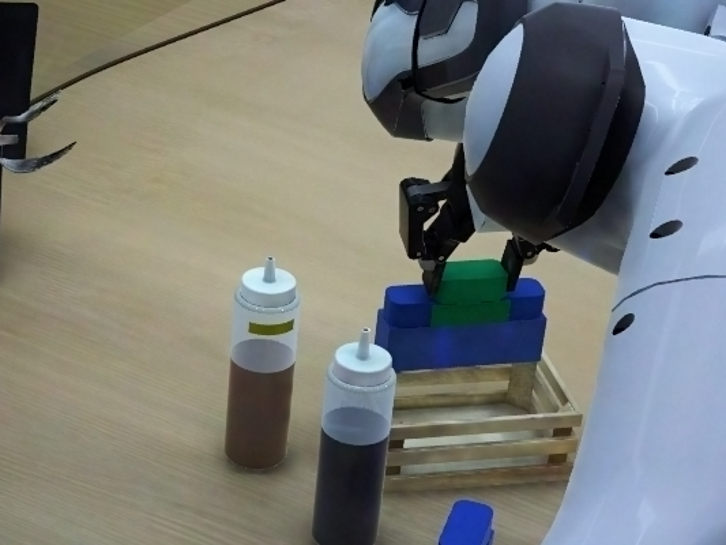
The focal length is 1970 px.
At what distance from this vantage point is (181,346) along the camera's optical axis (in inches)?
64.43

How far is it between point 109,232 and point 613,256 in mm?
1035

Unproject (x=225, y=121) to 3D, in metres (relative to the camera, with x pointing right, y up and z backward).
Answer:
(-0.141, 0.155, -2.025)

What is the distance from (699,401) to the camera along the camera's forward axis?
653 mm

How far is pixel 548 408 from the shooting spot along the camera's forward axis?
154.7 cm

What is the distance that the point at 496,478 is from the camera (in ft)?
4.91

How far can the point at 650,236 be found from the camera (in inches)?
27.99

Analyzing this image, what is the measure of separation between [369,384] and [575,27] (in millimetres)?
574

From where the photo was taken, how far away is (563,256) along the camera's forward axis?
1835 mm

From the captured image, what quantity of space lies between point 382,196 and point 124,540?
602 millimetres

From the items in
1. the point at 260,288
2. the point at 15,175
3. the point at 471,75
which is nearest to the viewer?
the point at 471,75

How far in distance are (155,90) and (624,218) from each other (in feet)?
4.42

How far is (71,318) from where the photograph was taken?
5.448 feet

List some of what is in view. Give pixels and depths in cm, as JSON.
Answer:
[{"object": "blue toy block", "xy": [395, 333], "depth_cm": 147.2}, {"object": "green toy block", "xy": [476, 303], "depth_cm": 147.9}, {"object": "squeeze bottle", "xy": [350, 489], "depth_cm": 137.7}]

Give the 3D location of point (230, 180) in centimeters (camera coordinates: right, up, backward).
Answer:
(-12.8, 8.9, -191.1)

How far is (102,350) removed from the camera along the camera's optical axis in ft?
5.31

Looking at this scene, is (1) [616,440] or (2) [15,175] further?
(2) [15,175]

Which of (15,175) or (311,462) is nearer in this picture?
(311,462)
